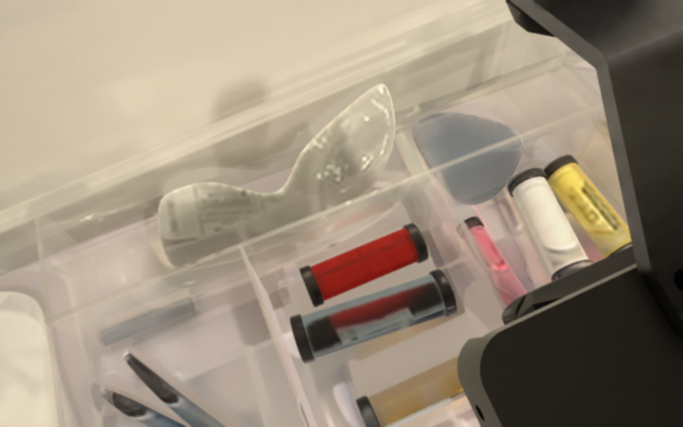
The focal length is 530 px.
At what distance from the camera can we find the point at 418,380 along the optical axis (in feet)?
0.68

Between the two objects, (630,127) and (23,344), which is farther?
(23,344)

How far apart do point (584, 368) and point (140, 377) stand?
201mm

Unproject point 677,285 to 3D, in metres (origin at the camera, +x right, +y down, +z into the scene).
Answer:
(0.049, 0.010, 0.077)

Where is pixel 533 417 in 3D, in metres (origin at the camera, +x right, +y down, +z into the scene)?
(0.025, 0.027, 0.070)

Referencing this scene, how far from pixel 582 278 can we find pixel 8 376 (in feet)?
0.67

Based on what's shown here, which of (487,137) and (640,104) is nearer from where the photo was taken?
(640,104)

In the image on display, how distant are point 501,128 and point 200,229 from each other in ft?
0.50

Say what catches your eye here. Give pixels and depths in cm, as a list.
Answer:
- yellow cylinder (563, 175): 24.7 cm
- white cylinder (552, 221): 23.4 cm
- red cylinder (330, 277): 23.0 cm
- translucent blue-grey cylinder (345, 329): 21.7 cm

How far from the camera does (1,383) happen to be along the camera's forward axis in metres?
0.20

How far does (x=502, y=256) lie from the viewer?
0.24m

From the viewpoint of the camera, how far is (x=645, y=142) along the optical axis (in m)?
0.08

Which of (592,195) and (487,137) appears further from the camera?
(487,137)

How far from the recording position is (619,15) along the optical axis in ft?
0.28

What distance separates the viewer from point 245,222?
8.85 inches

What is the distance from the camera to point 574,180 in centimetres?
24.4

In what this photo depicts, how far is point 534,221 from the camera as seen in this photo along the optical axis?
0.24 metres

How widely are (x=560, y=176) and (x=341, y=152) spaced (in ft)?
0.34
